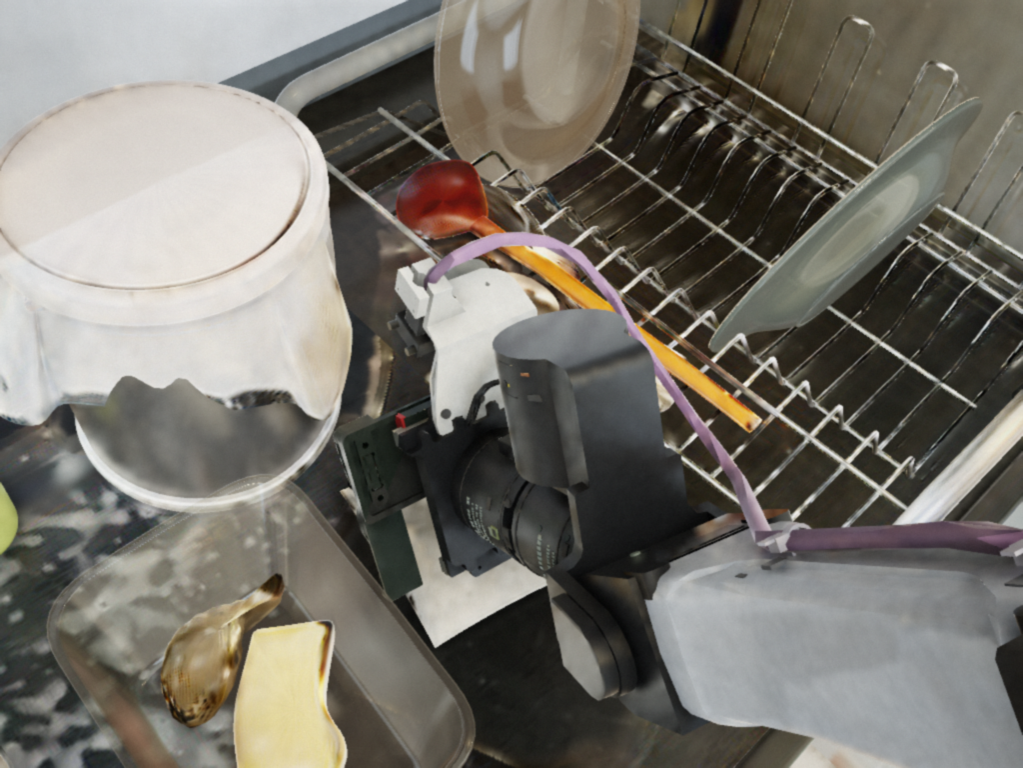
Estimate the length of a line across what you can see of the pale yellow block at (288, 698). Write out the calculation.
True size ≈ 4.8 cm
Endpoints: (235, 704), (326, 694)
Apparent size = √((326 − 235)² + (704 − 694)²) = 92 px
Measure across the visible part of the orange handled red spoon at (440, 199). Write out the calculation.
True size ≈ 5.9 cm
Endpoints: (396, 201), (486, 198)
Apparent size = √((486 − 396)² + (201 − 198)²) = 90 px
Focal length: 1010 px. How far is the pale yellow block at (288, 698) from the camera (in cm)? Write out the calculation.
Depth = focal length × true size ÷ apparent size = 1010 × 4.8 ÷ 92 = 52.7 cm
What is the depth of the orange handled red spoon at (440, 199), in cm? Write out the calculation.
Depth = focal length × true size ÷ apparent size = 1010 × 5.9 ÷ 90 = 66.2 cm
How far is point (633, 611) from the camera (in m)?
0.35
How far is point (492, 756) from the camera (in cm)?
55.2
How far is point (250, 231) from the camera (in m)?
0.51
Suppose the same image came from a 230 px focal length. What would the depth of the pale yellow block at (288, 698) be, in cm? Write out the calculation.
Depth = focal length × true size ÷ apparent size = 230 × 4.8 ÷ 92 = 12.0 cm
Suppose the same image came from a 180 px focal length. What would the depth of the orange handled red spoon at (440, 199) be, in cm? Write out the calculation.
Depth = focal length × true size ÷ apparent size = 180 × 5.9 ÷ 90 = 11.8 cm
